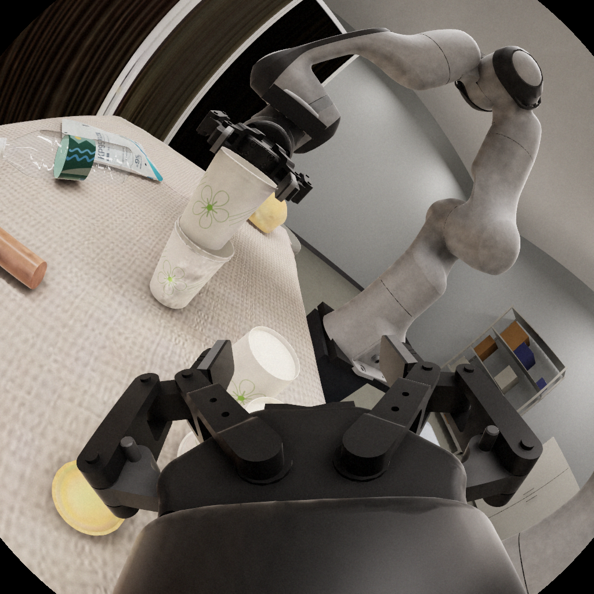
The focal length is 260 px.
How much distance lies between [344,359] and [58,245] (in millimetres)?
457

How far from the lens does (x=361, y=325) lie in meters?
0.467

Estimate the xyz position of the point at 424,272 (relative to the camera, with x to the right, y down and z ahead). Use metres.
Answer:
(0.219, -0.041, 0.415)

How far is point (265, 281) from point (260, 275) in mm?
17

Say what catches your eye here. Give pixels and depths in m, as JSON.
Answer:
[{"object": "brown wooden stick", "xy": [23, 259], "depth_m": 0.128}, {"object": "white paper cup", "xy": [180, 268], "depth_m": 0.236}, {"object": "clear plastic water bottle", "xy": [34, 162], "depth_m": 0.171}]

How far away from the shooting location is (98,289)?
0.208 m

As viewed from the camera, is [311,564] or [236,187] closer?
[311,564]

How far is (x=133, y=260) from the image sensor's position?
0.891 ft

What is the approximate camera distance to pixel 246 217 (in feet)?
0.767

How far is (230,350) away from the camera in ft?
0.469

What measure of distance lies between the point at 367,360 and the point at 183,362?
356 millimetres

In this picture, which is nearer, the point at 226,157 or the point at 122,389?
the point at 122,389

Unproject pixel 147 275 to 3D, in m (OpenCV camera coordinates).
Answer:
(-0.176, -0.026, 0.275)

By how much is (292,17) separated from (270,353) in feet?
5.122

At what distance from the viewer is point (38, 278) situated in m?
0.146

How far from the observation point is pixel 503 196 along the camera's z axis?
31.8 centimetres

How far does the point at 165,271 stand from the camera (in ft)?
0.793

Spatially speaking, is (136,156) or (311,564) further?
(136,156)
